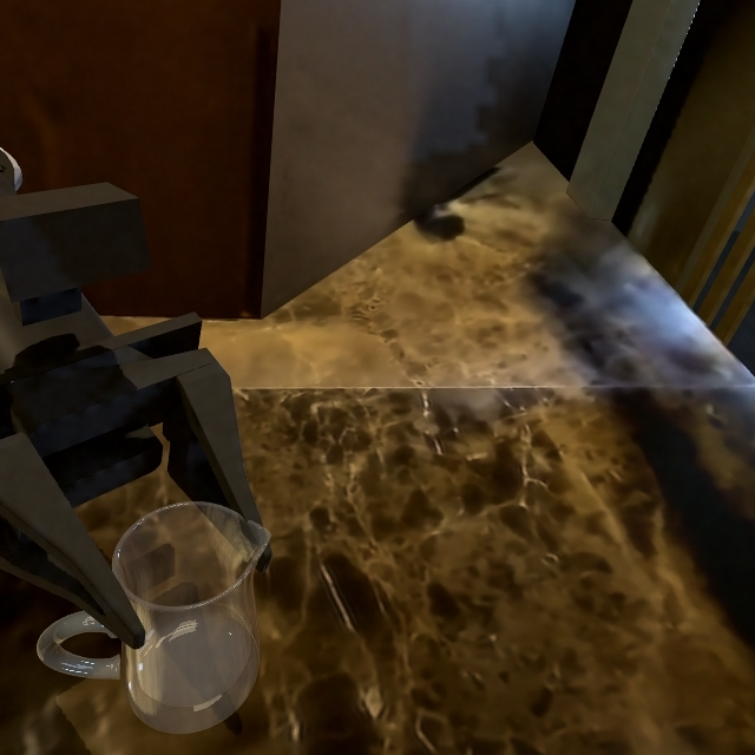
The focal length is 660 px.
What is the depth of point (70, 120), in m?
0.427
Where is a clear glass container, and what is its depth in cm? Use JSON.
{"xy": [210, 612], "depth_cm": 22.9}
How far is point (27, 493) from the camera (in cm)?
21.2
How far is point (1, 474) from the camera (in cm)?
20.9
